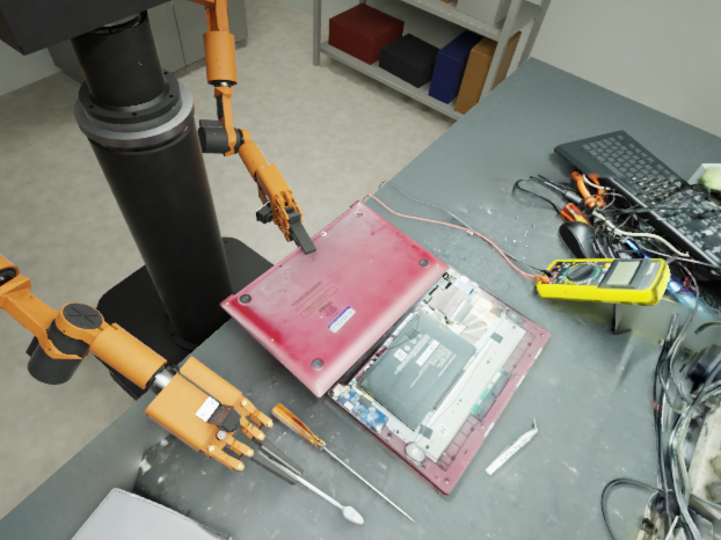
- Distance of the orange handled screwdriver at (311,437) relative to the yellow multimeter at (630,278)? [centimetres]
- Approx. 56.7 cm.
- Need depth of the red laptop bottom cover at (377,261) from the camera. [centimetres]
- Approx. 83.9 cm.
- If I'm looking through this camera, how far away is the black computer mouse at (584,236)? [centimetres]
- Approx. 93.6 cm.
- Depth-wise, which is further back, the black keyboard at (638,166) or the orange handled screwdriver at (311,437)?
- The black keyboard.
- Straight-line distance, the cable at (679,422) to the spot at pixel (351,231)? [centimetres]
- Approx. 61.6 cm.
